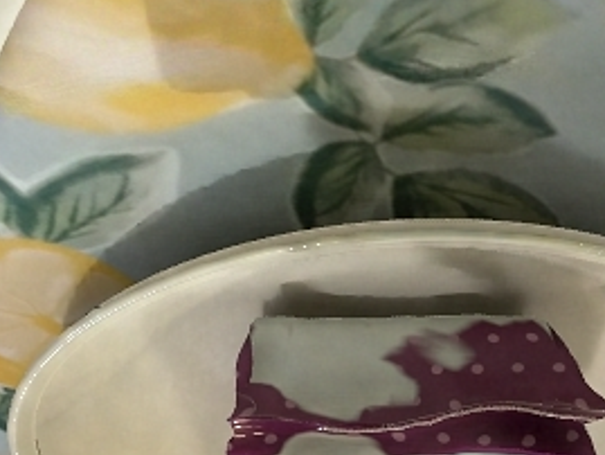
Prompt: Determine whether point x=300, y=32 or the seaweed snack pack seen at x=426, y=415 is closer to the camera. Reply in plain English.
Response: Point x=300, y=32, I think.

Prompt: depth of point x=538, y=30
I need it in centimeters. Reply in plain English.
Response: Depth: 17 centimetres.

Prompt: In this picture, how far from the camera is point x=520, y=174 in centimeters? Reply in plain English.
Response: I'd estimate 21 centimetres.

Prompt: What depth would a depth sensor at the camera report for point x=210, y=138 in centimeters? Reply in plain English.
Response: It's about 20 centimetres away.

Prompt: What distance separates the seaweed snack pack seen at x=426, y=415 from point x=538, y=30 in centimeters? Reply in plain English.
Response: They're about 9 centimetres apart.

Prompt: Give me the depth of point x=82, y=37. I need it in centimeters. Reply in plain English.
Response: 18 centimetres.

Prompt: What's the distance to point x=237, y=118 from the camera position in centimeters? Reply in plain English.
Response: I'd estimate 19 centimetres.

